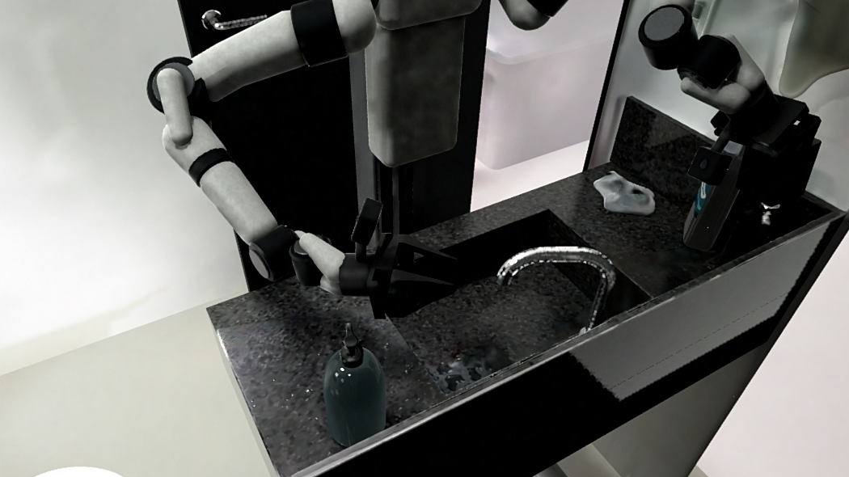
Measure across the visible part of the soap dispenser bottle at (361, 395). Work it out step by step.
Real span ~ 7.6 cm
Edge pixels: (324, 400), (385, 393)
Span in pixels = sqrt((385 - 324)**2 + (400 - 393)**2) = 61 px
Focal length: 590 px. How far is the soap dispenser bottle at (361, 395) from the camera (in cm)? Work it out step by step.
Distance from the camera = focal length * real span / span in pixels = 590 * 7.6 / 61 = 73.5 cm
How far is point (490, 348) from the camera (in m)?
1.035
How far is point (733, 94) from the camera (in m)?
0.739
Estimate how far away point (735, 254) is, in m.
0.974
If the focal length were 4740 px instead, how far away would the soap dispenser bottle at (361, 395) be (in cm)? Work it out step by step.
Distance from the camera = focal length * real span / span in pixels = 4740 * 7.6 / 61 = 590.6 cm
